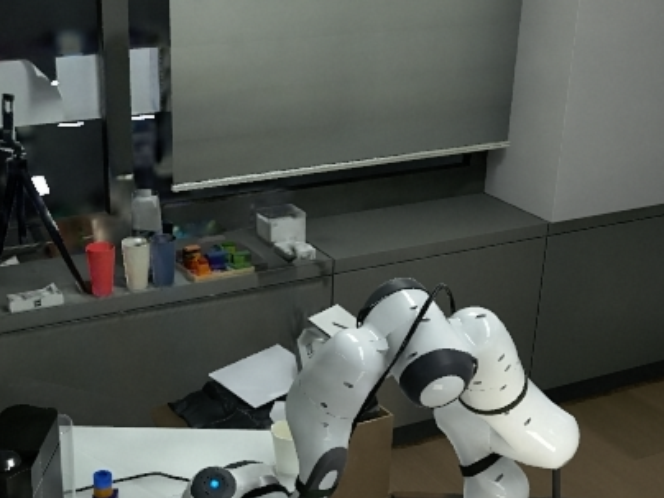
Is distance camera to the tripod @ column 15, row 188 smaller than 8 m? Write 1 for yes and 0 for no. 1
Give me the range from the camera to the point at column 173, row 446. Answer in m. 2.59
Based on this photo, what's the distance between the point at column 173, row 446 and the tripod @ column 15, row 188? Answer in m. 1.01
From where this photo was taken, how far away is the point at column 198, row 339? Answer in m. 3.47
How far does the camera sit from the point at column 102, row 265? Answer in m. 3.24
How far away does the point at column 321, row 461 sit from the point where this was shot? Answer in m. 1.65
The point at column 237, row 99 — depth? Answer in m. 3.59
